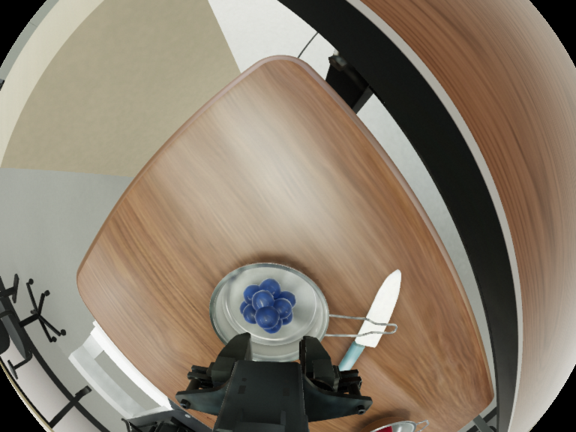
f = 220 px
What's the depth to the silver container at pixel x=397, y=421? Roughly 180 millimetres from the viewpoint.
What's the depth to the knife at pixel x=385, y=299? Roughly 186 millimetres from the viewpoint.
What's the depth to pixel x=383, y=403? Roughly 203 millimetres from the viewpoint.
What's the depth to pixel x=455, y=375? Roughly 201 millimetres from the viewpoint.
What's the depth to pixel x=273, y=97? Roughly 175 millimetres from the viewpoint.
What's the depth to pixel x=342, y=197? Roughly 182 millimetres from the viewpoint.
